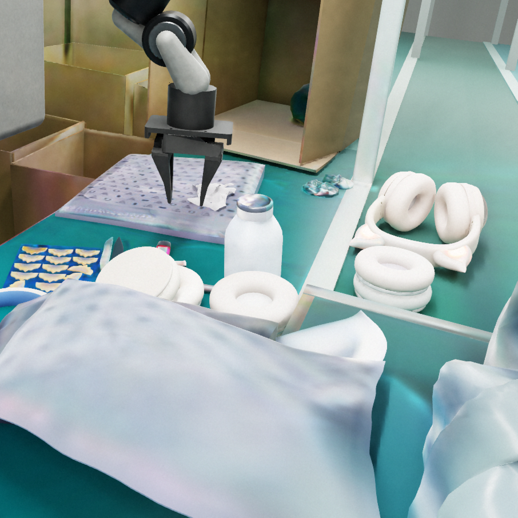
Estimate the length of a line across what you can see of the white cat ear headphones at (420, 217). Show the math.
Physical span: about 15.8 cm
Edges: (371, 205), (480, 232)
Span in pixels = sqrt((480 - 371)^2 + (232 - 205)^2) = 112 px
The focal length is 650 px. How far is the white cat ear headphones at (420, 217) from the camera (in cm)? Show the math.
Distance = focal length * physical span / span in pixels = 650 * 15.8 / 112 = 91.7 cm
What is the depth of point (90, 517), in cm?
45.8
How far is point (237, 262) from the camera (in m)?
0.746
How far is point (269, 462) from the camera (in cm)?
36.9
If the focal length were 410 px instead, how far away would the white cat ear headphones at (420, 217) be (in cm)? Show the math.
Distance = focal length * physical span / span in pixels = 410 * 15.8 / 112 = 57.8 cm
